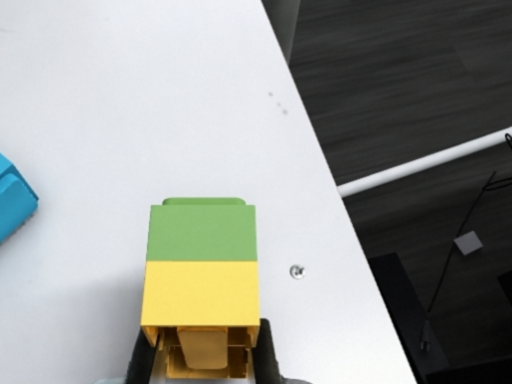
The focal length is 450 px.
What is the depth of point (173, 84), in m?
0.24
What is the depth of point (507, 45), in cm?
137.1
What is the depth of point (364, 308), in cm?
20.1
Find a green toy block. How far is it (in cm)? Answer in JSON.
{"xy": [225, 227], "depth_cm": 13.2}
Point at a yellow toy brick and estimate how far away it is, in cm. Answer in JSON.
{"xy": [203, 347], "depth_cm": 14.2}
